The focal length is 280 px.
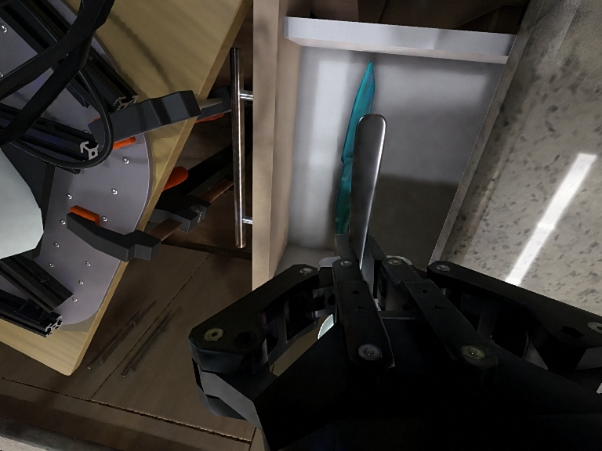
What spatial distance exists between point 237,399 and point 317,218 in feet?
0.95

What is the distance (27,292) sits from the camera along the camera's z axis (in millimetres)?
344

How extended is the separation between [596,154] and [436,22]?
0.33 metres

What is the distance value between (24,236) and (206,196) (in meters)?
0.21

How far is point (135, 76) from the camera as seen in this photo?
0.759 feet

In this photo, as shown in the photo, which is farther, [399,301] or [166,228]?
[166,228]

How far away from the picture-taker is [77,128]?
10.01 inches

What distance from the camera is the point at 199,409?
2.254 feet

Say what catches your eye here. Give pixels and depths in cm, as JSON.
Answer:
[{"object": "metal utensil", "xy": [364, 155], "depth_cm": 12.7}]

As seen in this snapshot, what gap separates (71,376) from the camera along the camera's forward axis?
0.73 m

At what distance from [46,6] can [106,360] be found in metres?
0.85

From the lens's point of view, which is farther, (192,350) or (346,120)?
(346,120)

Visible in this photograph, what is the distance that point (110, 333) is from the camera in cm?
85.0

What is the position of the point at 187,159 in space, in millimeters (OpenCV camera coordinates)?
(-466, -273, 1166)

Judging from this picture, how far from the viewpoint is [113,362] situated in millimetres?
773

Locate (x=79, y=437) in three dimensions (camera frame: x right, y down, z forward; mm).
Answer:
(-484, 463, 619)

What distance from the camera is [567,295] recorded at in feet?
0.67

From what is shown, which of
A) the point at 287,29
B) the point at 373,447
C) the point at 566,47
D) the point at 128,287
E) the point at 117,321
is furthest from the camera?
the point at 128,287
